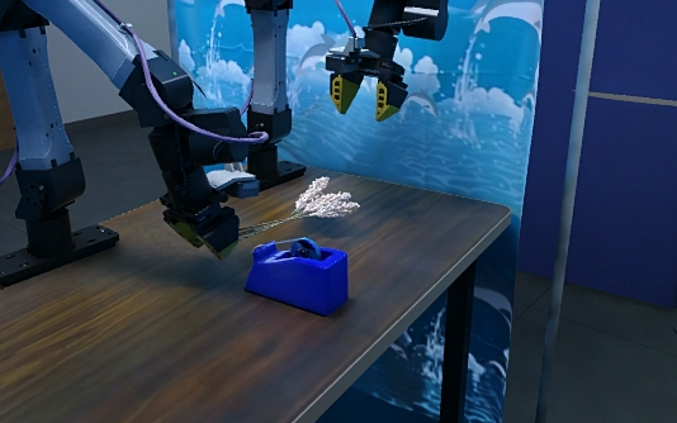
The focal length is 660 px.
3D dist the point at (624, 271) to the blue tape dispenser located at (275, 283) (cm) = 183.9
shallower of the point at (624, 271) and the point at (353, 43) = point at (353, 43)
the blue tape dispenser located at (275, 283) observed depth (cm) = 90.2
camera range to the point at (621, 161) (cm) = 225.7
the point at (42, 275) distance from viewpoint (cm) = 98.0
farther item, the point at (663, 337) vs the point at (20, 5) = point at (663, 337)
the point at (167, 321) observed depth (cm) = 86.3
